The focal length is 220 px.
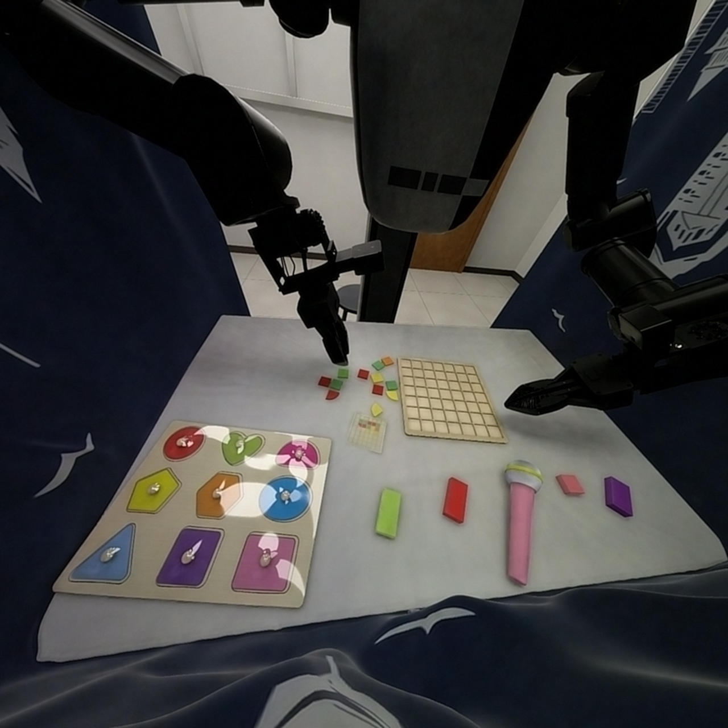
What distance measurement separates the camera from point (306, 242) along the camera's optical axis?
0.30 metres

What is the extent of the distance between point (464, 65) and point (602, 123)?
29.9 cm

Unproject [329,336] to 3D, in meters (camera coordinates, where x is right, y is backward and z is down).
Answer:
(-0.063, -0.393, -0.050)

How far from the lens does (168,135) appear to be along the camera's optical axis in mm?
230

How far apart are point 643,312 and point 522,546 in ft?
1.18

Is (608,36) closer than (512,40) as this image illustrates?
No

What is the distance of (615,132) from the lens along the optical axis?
377 mm

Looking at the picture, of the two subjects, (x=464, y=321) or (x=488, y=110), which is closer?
(x=488, y=110)

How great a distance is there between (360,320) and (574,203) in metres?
0.64

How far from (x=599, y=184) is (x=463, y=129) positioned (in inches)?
13.51

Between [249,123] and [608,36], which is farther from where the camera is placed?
[608,36]

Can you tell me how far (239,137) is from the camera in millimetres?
198

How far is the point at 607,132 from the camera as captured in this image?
0.38 meters

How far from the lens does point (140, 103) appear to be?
21.3 cm

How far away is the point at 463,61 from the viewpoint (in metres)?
0.27

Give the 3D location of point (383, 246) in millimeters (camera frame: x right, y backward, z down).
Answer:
(58, -661, -358)

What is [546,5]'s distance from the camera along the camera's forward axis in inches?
9.96
